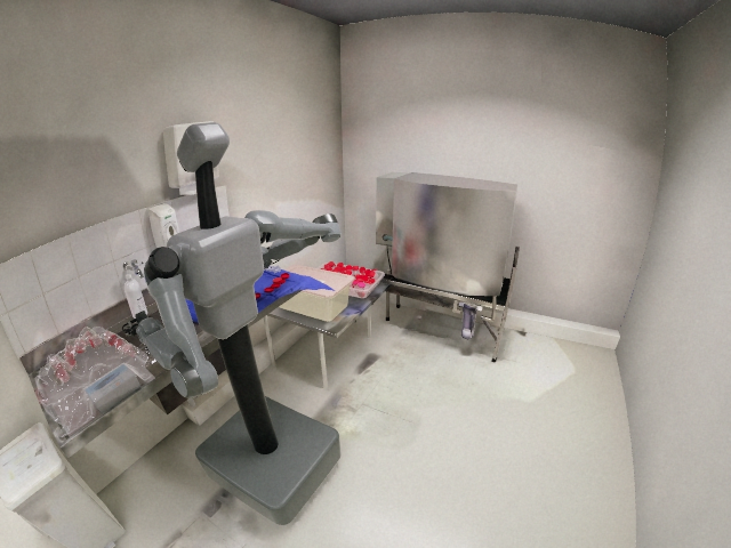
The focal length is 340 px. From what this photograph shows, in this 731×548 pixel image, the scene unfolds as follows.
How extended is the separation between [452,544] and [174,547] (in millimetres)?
1363

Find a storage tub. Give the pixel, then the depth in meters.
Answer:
(310,300), 2.050 meters

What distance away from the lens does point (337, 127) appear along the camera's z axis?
2845mm

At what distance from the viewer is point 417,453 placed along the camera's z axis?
1.71 metres

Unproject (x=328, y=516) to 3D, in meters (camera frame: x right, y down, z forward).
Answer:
(-0.184, 1.203, 1.353)

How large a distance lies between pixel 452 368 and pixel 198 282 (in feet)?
6.49

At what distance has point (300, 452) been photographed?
1.46 metres

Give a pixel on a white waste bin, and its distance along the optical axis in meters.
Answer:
(49,482), 0.710 meters

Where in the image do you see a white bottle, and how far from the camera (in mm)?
(135, 288), 1380 mm

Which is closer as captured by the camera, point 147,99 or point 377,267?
point 147,99

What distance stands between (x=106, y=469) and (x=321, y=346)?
5.252 ft

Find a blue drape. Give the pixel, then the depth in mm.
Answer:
(298,280), 1814 mm

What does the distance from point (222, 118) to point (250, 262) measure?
120.0 centimetres

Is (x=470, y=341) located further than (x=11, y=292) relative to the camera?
Yes

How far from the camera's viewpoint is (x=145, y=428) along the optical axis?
1.57m

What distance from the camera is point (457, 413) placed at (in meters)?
1.97

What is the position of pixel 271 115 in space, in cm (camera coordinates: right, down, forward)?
(-65.7, -110.3, 209.8)

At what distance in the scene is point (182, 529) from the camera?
1.17 meters

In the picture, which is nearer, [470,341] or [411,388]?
[411,388]

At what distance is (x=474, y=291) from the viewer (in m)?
2.33

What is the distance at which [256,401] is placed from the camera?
4.239ft
